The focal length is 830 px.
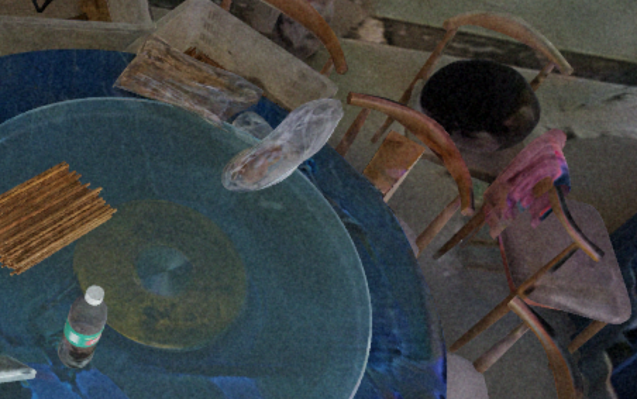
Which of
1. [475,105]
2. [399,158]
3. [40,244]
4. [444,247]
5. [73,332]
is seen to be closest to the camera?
[73,332]

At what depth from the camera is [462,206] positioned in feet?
7.77

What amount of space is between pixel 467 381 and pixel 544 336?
0.27m

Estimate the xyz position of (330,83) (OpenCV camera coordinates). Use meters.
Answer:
(0.034, -0.348, 2.558)

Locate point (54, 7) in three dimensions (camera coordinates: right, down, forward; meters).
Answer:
(-0.829, -0.602, 2.579)

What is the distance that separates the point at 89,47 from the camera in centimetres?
241.9

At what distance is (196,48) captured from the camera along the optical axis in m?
2.67

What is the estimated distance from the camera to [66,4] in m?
2.61

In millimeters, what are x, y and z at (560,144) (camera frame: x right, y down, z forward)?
(743, -167, 2679)

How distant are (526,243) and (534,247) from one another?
0.101ft

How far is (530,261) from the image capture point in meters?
2.73

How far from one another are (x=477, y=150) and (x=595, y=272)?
0.56m

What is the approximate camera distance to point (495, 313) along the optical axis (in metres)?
2.75

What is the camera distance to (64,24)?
2274 mm

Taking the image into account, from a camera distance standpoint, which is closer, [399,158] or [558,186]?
[399,158]

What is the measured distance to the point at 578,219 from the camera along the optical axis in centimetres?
295.3

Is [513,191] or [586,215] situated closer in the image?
[513,191]

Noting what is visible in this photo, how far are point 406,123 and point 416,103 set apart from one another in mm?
551

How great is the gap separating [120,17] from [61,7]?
0.20 m

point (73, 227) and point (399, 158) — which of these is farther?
point (399, 158)

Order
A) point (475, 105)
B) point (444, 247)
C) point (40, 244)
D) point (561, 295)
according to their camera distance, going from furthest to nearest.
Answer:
1. point (444, 247)
2. point (475, 105)
3. point (561, 295)
4. point (40, 244)

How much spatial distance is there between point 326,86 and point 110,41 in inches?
25.80

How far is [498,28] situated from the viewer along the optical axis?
3.04 m
